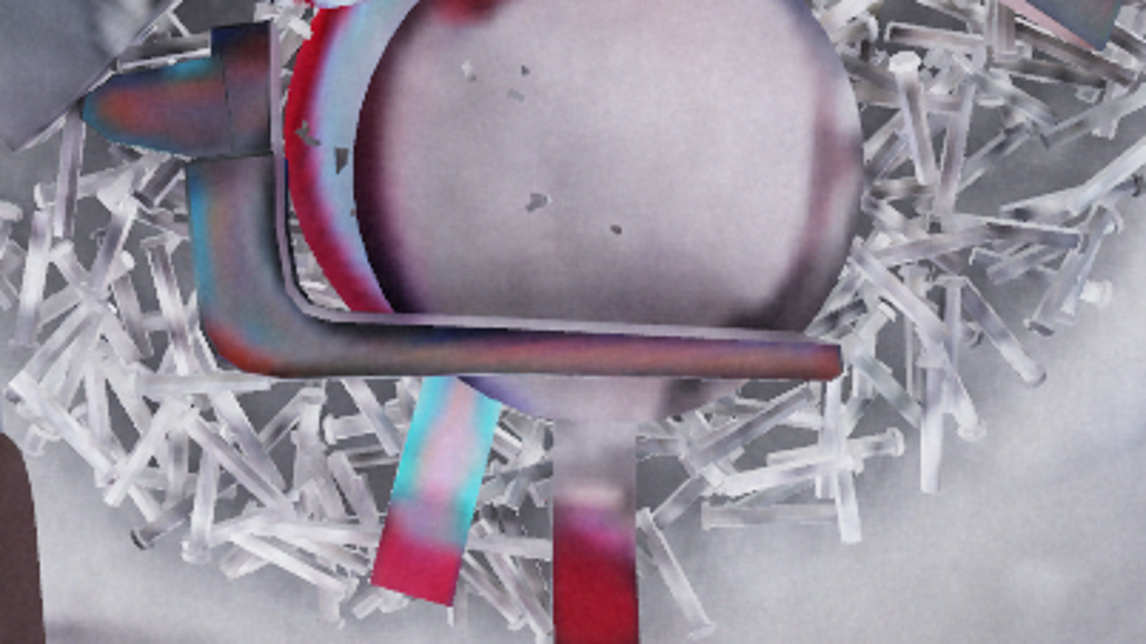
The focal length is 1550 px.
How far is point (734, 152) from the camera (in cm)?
18.4
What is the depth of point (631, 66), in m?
0.183
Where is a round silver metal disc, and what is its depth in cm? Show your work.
Position in the image: (694, 138)
Edge pixels: (362, 108), (860, 133)
Apparent size = √((860 − 362)² + (133 − 108)²) = 499 px
Actual size ≈ 5.9 cm
Depth = focal length × actual size ÷ apparent size = 1550 × 5.9 ÷ 499 = 18.3 cm
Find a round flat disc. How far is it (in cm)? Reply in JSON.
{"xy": [315, 95], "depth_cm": 18.3}
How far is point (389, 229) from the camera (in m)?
0.184
